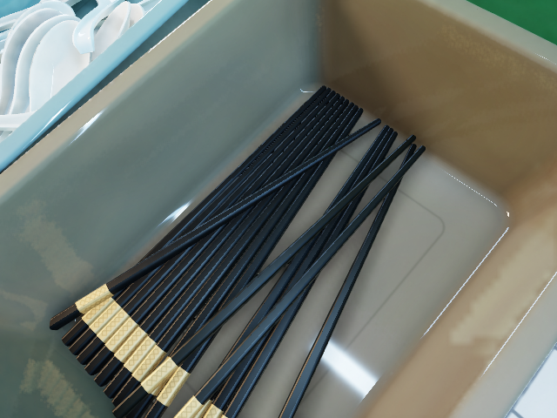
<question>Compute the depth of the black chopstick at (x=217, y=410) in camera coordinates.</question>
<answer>24.6 cm.</answer>
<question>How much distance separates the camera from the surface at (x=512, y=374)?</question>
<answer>16.4 cm.</answer>
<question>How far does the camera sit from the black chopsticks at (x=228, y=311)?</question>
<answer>26.2 cm.</answer>
